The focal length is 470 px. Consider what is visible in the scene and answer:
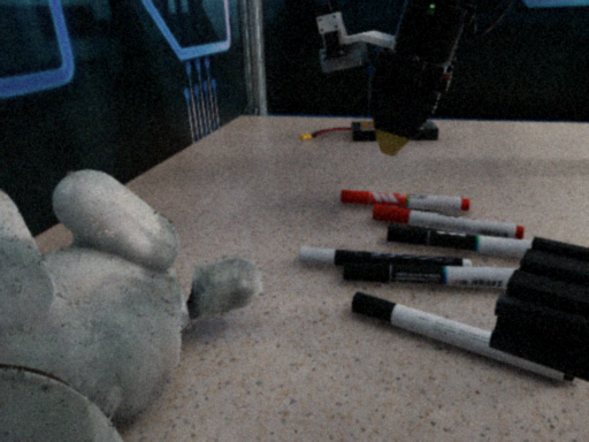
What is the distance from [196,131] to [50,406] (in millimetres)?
718

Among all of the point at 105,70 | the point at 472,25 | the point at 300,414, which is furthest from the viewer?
the point at 105,70

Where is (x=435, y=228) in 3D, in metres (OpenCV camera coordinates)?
(0.141, 0.007, 0.473)

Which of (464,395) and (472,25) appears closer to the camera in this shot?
(464,395)

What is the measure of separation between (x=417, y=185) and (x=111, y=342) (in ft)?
1.481

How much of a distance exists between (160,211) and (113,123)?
6.12 inches

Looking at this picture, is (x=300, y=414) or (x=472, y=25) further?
(x=472, y=25)

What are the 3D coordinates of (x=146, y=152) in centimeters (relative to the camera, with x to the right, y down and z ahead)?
(-21.7, -10.0, 69.1)

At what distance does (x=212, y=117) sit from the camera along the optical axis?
0.896 m

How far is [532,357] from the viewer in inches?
6.20

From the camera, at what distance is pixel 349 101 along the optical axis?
1.028 metres

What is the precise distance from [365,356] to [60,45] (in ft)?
1.518

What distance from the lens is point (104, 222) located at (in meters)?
0.267

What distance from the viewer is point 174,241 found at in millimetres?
286

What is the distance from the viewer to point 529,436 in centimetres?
24.7

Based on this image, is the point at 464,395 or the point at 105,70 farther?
the point at 105,70

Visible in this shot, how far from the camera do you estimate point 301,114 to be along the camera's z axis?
1067 mm

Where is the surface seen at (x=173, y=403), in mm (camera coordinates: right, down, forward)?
(-71, 107, 276)

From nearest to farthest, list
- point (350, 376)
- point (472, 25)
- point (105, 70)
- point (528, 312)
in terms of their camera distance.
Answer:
1. point (528, 312)
2. point (350, 376)
3. point (472, 25)
4. point (105, 70)

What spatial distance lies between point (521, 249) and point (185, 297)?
288 mm

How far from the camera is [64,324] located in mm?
222

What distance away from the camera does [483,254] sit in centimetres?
42.6

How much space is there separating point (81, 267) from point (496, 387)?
0.813ft
